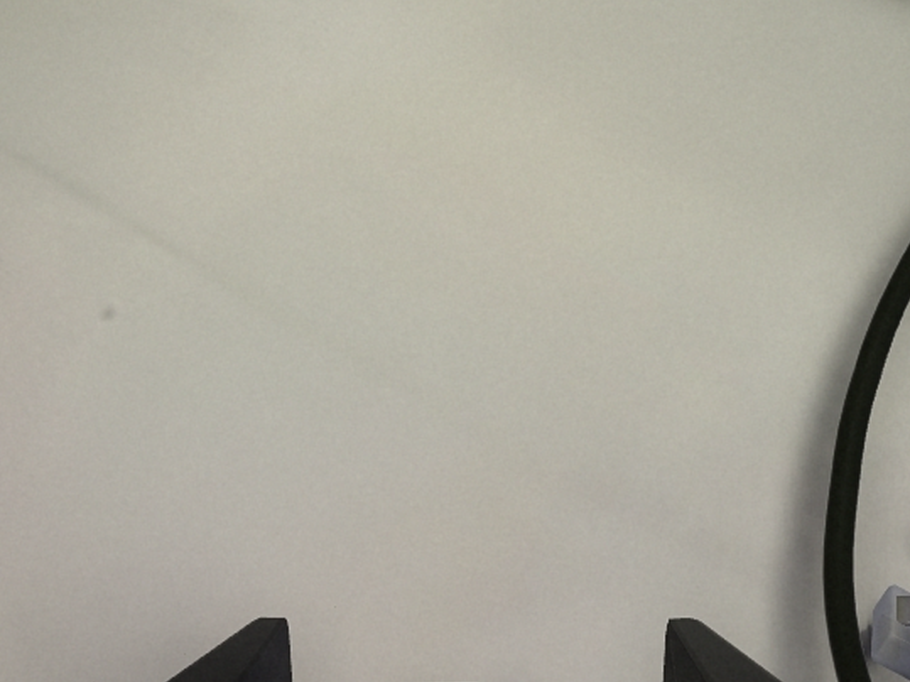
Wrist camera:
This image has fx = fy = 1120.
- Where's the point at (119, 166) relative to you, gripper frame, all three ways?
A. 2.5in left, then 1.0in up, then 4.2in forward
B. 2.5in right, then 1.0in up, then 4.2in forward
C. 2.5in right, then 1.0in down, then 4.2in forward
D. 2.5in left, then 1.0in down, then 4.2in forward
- A
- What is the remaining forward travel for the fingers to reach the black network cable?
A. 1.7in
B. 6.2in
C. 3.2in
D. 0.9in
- A
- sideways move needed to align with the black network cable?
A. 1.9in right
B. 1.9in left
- A
